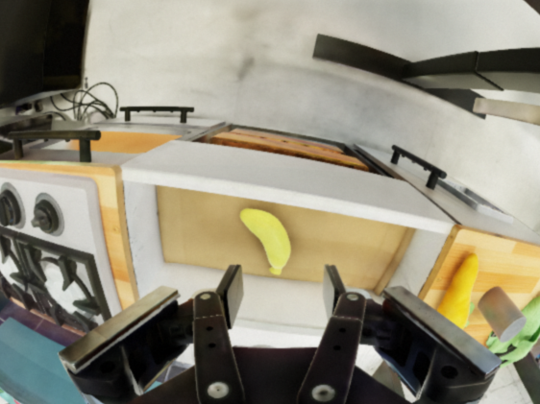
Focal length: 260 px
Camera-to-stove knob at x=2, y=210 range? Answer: 16.5 cm
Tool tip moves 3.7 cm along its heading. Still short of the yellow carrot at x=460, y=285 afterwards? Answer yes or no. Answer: yes
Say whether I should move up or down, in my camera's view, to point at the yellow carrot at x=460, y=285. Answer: down
